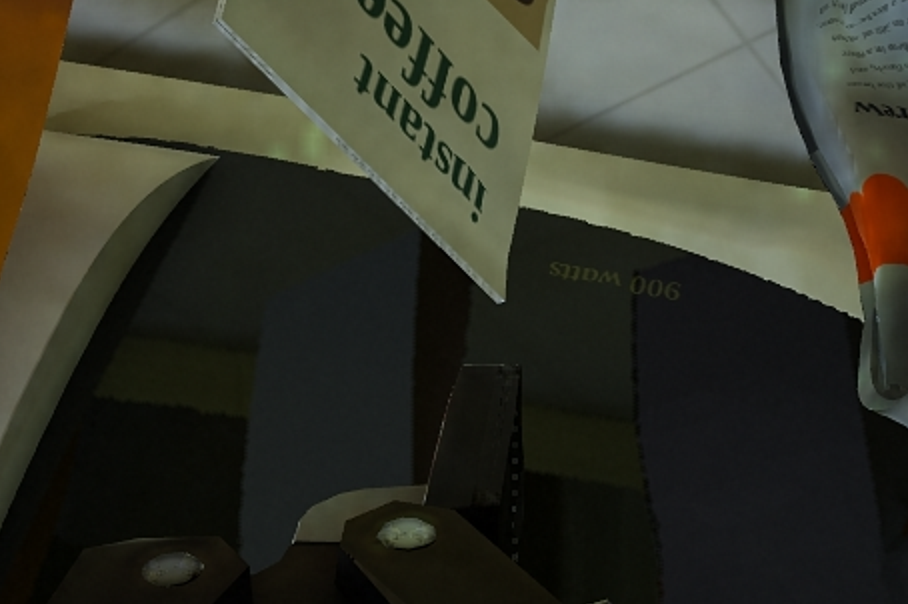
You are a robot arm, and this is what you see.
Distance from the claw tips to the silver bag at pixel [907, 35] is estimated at 19.2 cm.
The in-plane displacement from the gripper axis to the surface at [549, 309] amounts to 4.0 cm left and 6.5 cm down.
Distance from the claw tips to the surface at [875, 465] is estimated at 22.5 cm.
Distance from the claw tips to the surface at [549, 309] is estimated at 23.0 cm.
